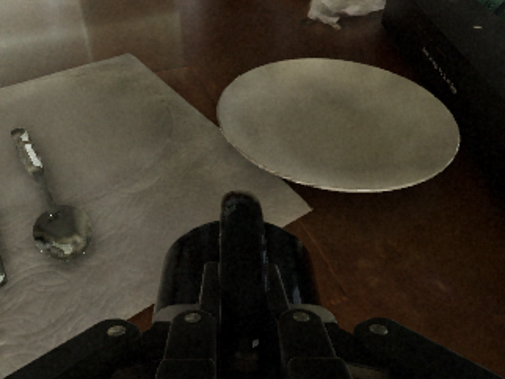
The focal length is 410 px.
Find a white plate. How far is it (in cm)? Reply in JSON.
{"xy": [281, 104], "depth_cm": 43.8}
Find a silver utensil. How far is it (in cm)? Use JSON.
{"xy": [71, 232], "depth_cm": 30.8}
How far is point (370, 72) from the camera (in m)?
0.456
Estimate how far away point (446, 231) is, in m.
0.314
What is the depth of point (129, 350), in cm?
9.7
